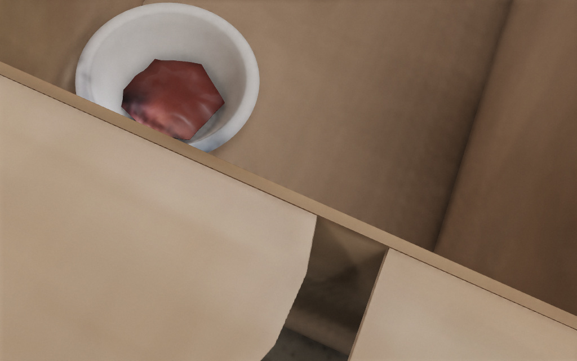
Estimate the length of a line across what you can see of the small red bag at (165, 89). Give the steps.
Real size ~ 7.0 cm
Endpoints: (144, 69), (202, 125)
Size in pixels = sqrt((202 - 144)**2 + (125 - 69)**2) = 81 px
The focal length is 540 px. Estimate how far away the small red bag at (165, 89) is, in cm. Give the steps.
Distance = focal length * real size / size in pixels = 540 * 7.0 / 81 = 46.7 cm
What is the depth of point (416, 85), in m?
0.490
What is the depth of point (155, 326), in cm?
14.4
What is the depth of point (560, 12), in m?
0.379
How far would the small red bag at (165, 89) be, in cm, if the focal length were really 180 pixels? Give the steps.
Distance = focal length * real size / size in pixels = 180 * 7.0 / 81 = 15.6 cm
